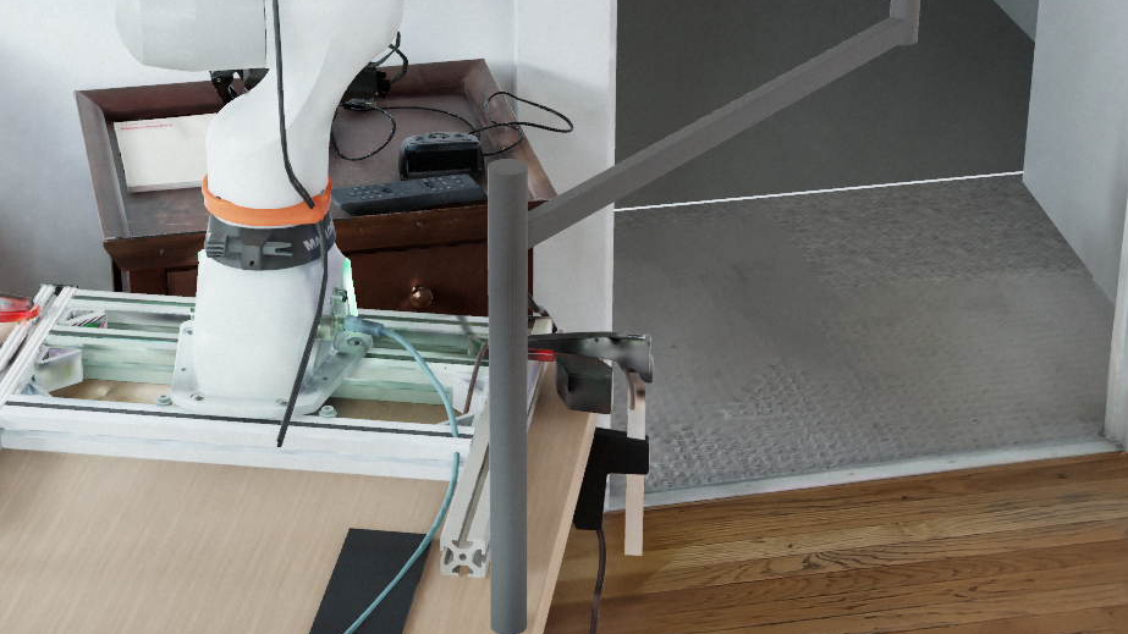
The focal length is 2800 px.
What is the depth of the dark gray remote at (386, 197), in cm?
329.5
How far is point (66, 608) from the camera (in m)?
2.316
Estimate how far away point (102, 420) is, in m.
2.524
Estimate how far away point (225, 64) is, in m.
2.477
